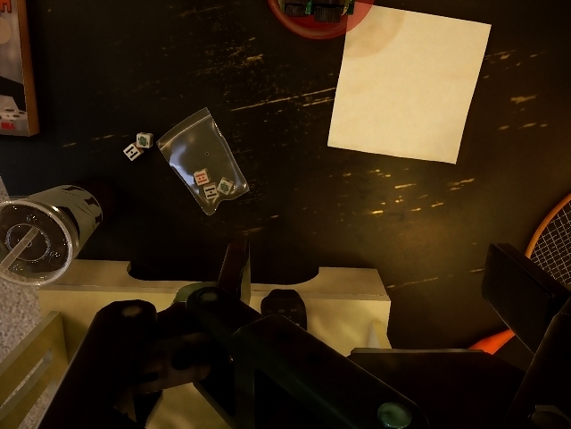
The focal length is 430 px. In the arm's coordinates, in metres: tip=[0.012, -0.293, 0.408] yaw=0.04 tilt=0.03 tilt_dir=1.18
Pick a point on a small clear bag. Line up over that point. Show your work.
Small clear bag: at (211, 161)
Where the gripper would land: (304, 130)
Error right in the picture ≈ -0.114 m
Error up in the picture ≈ -0.038 m
Picture right, in the arm's axes = (cos(yaw), sin(yaw)) = (cos(0.04), sin(0.04)) = (0.999, 0.040)
Picture up, in the arm's axes = (-sin(yaw), cos(yaw)) = (-0.040, 0.999)
Move = error right × picture right + error up × picture up = -0.114 × (0.999, 0.040) + (-0.038) × (-0.040, 0.999) = (-0.112, -0.043) m
New position = tip + move = (0.012, -0.293) + (-0.112, -0.043) = (-0.100, -0.336) m
Distance to move = √((-0.112)² + (-0.043)²) = 0.120 m
Lined up before the move (within 0.02 m)? 0.120 ≥ 0.02, so no
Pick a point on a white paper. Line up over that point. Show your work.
White paper: at (387, 106)
Where the gripper would land: (304, 130)
Error right in the picture ≈ 0.102 m
Error up in the picture ≈ 0.029 m
Picture right, in the arm's axes = (cos(yaw), sin(yaw)) = (cos(0.04), sin(0.04)) = (0.999, 0.040)
Picture up, in the arm's axes = (-sin(yaw), cos(yaw)) = (-0.040, 0.999)
Move = error right × picture right + error up × picture up = 0.102 × (0.999, 0.040) + 0.029 × (-0.040, 0.999) = (0.101, 0.033) m
New position = tip + move = (0.012, -0.293) + (0.101, 0.033) = (0.113, -0.260) m
Distance to move = √(0.101² + 0.033²) = 0.106 m
Lined up before the move (within 0.02 m)? 0.106 ≥ 0.02, so no
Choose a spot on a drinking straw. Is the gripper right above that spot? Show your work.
Drinking straw: at (23, 244)
Where the gripper would land: (304, 130)
Error right in the picture ≈ -0.272 m
Error up in the picture ≈ -0.091 m
Picture right, in the arm's axes = (cos(yaw), sin(yaw)) = (cos(0.04), sin(0.04)) = (0.999, 0.040)
Picture up, in the arm's axes = (-sin(yaw), cos(yaw)) = (-0.040, 0.999)
Move = error right × picture right + error up × picture up = -0.272 × (0.999, 0.040) + (-0.091) × (-0.040, 0.999) = (-0.268, -0.102) m
New position = tip + move = (0.012, -0.293) + (-0.268, -0.102) = (-0.256, -0.395) m
Distance to move = √((-0.268)² + (-0.102)²) = 0.287 m
Lined up (within 0.02 m)? 0.287 ≥ 0.02, so no
